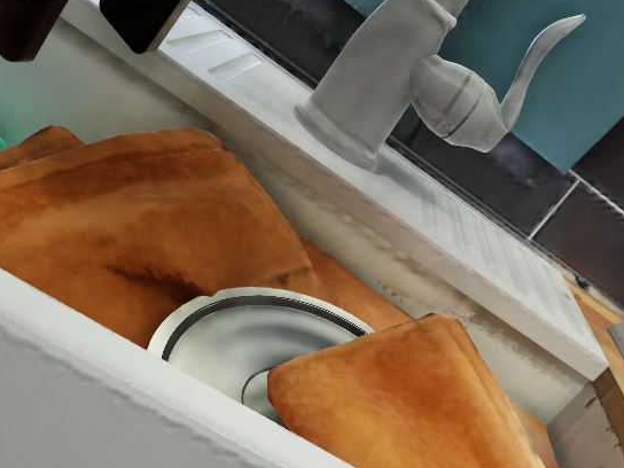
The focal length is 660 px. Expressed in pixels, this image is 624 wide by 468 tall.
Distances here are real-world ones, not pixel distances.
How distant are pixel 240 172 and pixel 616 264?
0.829 ft

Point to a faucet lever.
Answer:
[451,102]

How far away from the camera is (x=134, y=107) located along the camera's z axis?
0.936 ft

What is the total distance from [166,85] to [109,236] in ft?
0.297

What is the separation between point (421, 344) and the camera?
0.752 ft

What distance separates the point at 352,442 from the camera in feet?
0.586

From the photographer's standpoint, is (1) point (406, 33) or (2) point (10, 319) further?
(1) point (406, 33)

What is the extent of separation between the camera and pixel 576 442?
0.278m

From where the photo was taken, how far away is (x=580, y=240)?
39.0 cm

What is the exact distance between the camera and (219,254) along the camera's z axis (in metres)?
0.240

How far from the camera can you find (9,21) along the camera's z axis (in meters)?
0.196

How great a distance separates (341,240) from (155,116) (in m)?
0.089

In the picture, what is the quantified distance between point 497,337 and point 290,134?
129mm

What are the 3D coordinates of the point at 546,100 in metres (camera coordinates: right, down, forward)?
(0.121, -0.069, 0.335)

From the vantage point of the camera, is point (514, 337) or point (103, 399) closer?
point (103, 399)

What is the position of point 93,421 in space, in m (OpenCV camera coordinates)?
(-0.042, 0.037, 0.136)

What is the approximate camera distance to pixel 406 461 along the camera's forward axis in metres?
0.182
